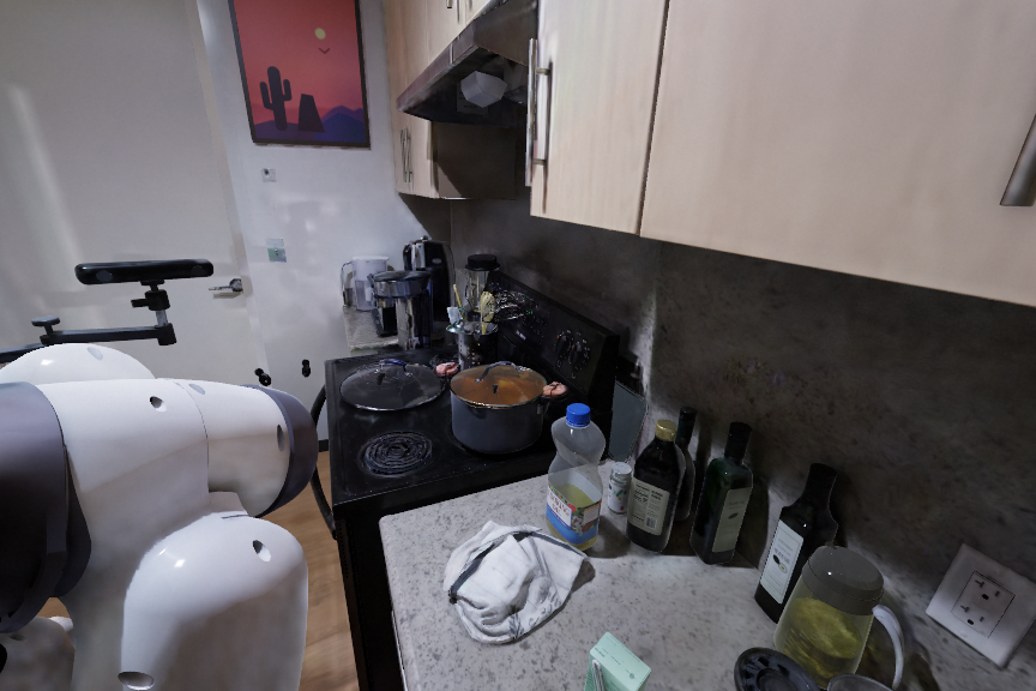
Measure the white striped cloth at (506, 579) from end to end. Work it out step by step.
Actual size ≈ 21.3 cm
Edges: (475, 639), (535, 527)
Apparent size = sqrt((535 - 475)^2 + (639 - 527)^2) = 127 px
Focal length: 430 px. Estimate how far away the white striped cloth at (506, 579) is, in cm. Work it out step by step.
Distance from the camera = focal length * actual size / apparent size = 430 * 21.3 / 127 = 72.1 cm
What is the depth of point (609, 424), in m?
1.026
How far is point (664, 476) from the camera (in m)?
0.738
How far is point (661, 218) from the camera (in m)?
0.474
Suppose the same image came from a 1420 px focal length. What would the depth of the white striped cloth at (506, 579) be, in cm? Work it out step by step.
Distance from the camera = focal length * actual size / apparent size = 1420 * 21.3 / 127 = 238.2 cm
